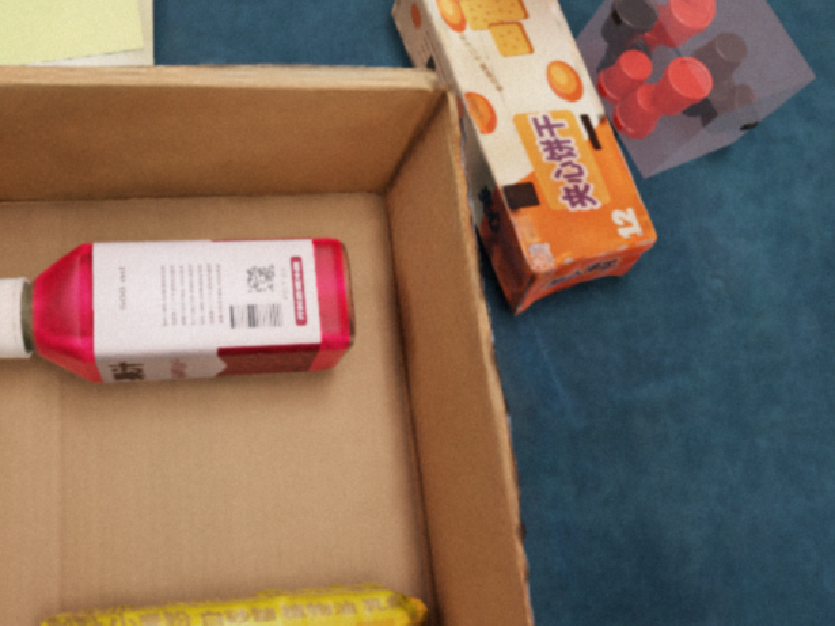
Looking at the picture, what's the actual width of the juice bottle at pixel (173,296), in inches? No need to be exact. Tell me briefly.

Around 3 in across.

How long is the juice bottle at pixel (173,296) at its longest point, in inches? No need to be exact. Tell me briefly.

Somewhere around 7 in.

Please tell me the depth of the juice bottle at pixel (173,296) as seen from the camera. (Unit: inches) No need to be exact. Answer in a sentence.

It's about 16 in away.

